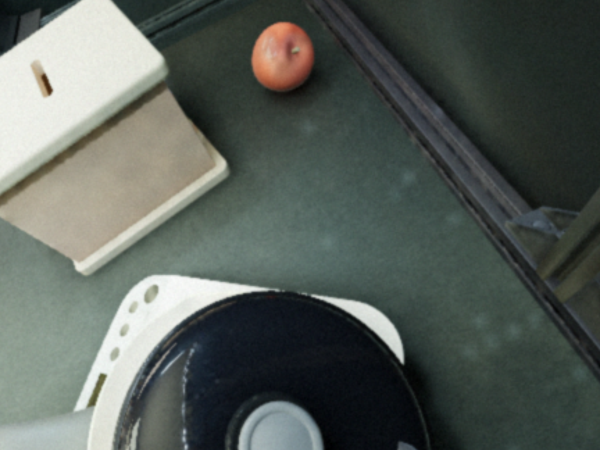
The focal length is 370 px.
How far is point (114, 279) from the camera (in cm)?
29.1
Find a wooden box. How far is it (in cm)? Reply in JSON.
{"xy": [70, 124], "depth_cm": 21.4}
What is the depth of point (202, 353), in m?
0.140
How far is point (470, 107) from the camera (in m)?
0.233
